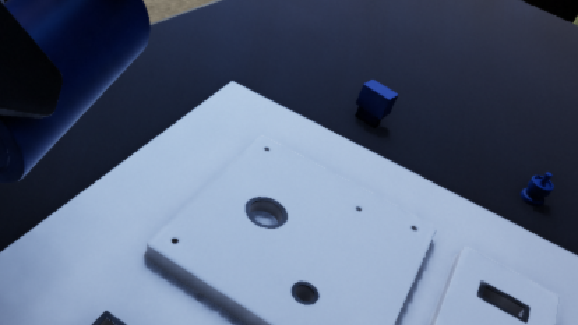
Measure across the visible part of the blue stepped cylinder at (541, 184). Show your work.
Actual size ≈ 2.3 cm
Edges: (527, 203), (551, 173)
Size in the image = sqrt((551 - 527)^2 + (203 - 173)^2) = 38 px
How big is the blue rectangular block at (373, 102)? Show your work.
Actual size ≈ 2.8 cm
Edges: (363, 121), (383, 86)
Size in the image = sqrt((383 - 363)^2 + (121 - 86)^2) = 40 px
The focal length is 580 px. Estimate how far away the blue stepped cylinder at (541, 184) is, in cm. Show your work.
Depth = focal length * actual size / size in the image = 580 * 2.3 / 38 = 35.1 cm
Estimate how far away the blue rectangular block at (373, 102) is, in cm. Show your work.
Depth = focal length * actual size / size in the image = 580 * 2.8 / 40 = 40.6 cm
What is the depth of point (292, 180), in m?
0.312
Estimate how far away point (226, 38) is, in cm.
45.2
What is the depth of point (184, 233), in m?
0.268
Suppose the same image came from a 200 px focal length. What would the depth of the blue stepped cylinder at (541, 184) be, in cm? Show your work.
Depth = focal length * actual size / size in the image = 200 * 2.3 / 38 = 12.1 cm
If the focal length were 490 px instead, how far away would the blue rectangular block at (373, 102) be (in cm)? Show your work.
Depth = focal length * actual size / size in the image = 490 * 2.8 / 40 = 34.3 cm
